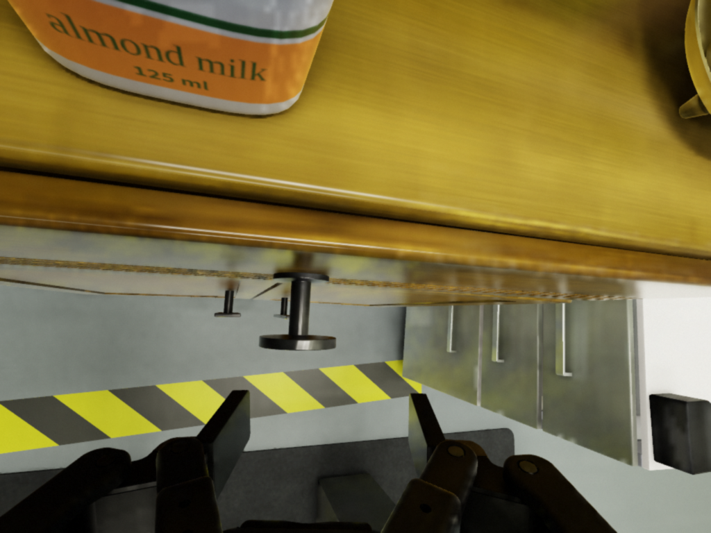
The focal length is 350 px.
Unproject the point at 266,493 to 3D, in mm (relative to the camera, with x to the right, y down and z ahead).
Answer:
(-203, 520, 812)

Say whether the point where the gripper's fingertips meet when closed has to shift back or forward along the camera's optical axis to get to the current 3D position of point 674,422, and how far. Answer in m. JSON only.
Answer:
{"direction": "forward", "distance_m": 0.214}

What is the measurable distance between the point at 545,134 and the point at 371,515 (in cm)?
76.7

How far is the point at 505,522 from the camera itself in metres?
0.095

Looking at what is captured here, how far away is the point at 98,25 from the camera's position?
0.257ft

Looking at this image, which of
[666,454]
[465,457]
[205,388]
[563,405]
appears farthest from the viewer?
[205,388]

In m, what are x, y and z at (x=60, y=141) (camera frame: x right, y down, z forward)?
(-0.081, -0.035, 0.097)

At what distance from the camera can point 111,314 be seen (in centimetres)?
75.9

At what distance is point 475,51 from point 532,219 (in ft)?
0.250

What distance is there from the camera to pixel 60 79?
99 mm

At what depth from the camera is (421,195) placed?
0.134 meters

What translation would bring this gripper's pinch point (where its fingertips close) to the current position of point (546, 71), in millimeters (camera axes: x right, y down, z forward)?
(100, -153, 9)

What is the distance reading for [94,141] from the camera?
0.329 feet

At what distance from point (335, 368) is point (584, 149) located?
818 millimetres

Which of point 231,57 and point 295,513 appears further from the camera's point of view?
point 295,513

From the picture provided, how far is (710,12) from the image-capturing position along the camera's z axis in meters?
0.192

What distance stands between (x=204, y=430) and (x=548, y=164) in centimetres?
17.4

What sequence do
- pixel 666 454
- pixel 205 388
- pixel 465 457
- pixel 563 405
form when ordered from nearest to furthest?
pixel 465 457
pixel 666 454
pixel 563 405
pixel 205 388

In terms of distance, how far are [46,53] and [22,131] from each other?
0.078ft

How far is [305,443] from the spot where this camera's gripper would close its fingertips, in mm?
802

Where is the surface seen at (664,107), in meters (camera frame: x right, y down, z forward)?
(0.168, -0.087, 0.192)

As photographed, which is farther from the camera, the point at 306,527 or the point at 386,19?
the point at 386,19

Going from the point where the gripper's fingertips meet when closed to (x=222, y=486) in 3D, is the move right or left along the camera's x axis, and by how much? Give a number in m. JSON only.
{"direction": "left", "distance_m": 0.034}

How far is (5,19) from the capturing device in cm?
9.7

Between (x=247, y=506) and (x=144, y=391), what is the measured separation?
346 mm

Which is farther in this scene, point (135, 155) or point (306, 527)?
point (135, 155)

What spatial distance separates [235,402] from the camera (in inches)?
5.41
